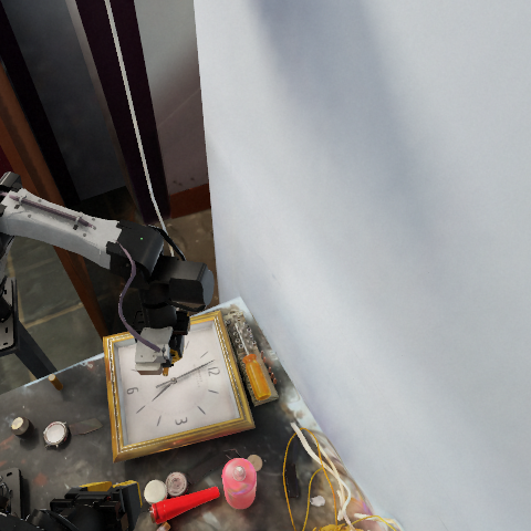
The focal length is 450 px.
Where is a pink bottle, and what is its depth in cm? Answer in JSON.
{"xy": [247, 493], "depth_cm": 67.9}
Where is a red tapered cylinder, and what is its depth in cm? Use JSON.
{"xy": [195, 499], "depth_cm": 76.2}
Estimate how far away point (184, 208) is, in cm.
229.9
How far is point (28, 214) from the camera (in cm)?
65.9
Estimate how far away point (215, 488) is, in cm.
77.5
